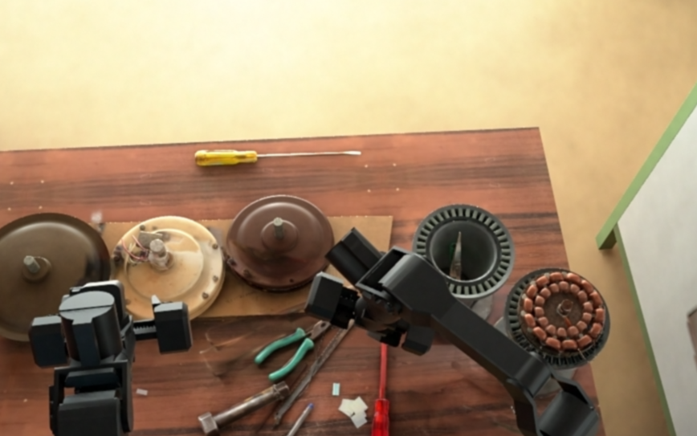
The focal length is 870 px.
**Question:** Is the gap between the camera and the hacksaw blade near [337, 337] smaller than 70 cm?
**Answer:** Nope

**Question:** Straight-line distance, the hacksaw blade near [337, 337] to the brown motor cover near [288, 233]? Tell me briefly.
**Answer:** Close to 19 cm.

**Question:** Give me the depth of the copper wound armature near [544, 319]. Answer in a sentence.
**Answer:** I'd estimate 123 cm.

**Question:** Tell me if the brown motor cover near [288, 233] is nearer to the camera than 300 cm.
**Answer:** Yep

